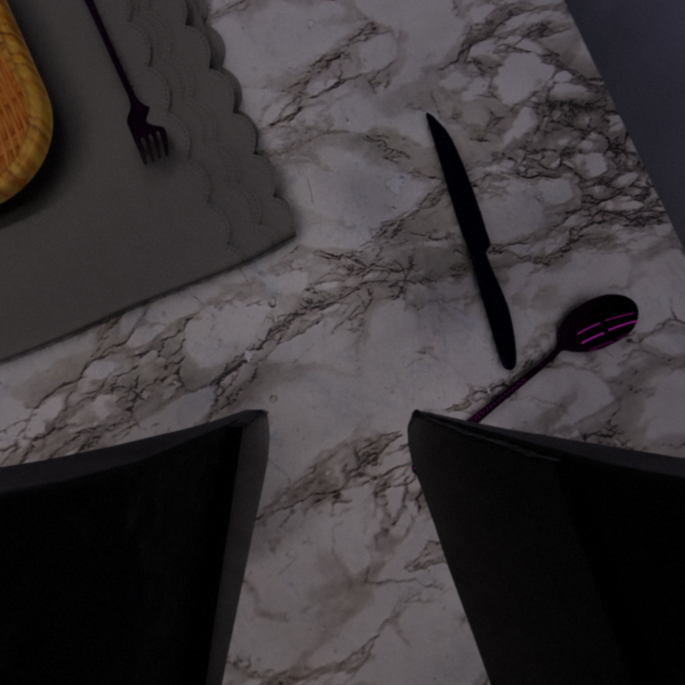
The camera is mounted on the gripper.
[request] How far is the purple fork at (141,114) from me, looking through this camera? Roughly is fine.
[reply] Roughly 0.19 m.
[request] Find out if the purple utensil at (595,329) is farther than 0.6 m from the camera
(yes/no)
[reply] No.
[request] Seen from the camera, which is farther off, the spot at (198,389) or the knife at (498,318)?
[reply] The knife at (498,318).
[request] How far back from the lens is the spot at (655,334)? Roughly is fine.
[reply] Roughly 0.27 m.
